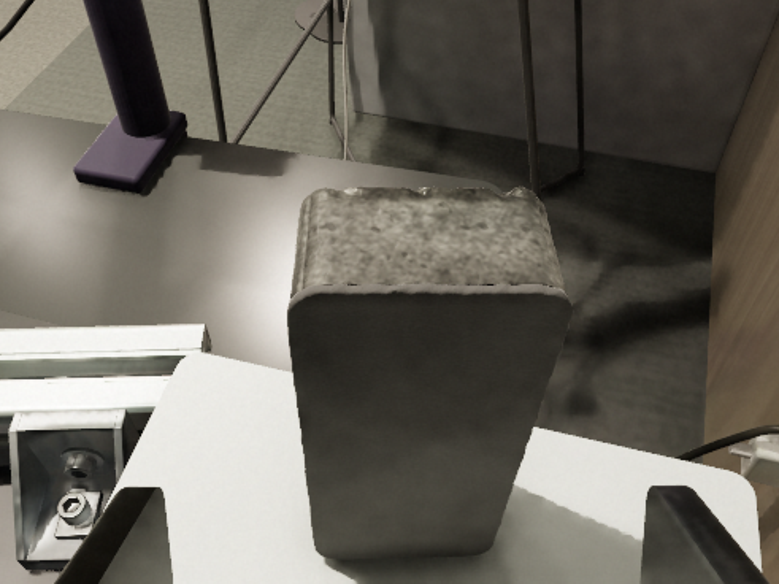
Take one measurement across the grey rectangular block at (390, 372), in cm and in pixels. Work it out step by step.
Real size ≈ 5.2 cm
Opposite edges: (291, 372), (553, 372)
Size in pixels = 553 − 291 = 262 px
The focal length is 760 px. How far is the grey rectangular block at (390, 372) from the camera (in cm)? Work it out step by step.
Distance from the camera = focal length × real size ÷ size in pixels = 760 × 5.2 ÷ 262 = 15.1 cm
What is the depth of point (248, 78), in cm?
173.6
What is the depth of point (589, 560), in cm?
23.1
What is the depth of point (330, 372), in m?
0.151
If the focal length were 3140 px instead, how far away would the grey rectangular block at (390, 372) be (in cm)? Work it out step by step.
Distance from the camera = focal length × real size ÷ size in pixels = 3140 × 5.2 ÷ 262 = 62.3 cm
